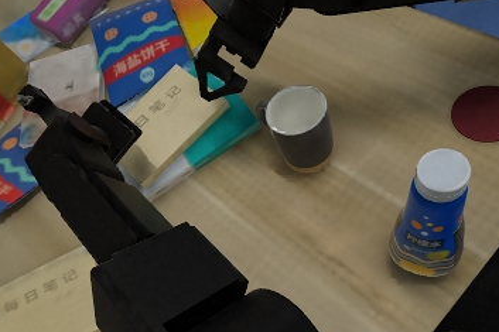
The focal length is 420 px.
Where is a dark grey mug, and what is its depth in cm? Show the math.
Location: (297, 113)
Endpoints: (282, 89), (322, 167)
Apparent span = sqrt((322 - 282)**2 + (167 - 89)**2) = 88 px
Physical span ~ 12.5 cm
Depth = focal length * physical span / apparent span = 420 * 12.5 / 88 = 59.7 cm
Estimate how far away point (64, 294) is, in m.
0.635
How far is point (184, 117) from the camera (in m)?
0.683
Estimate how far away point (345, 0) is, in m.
0.433
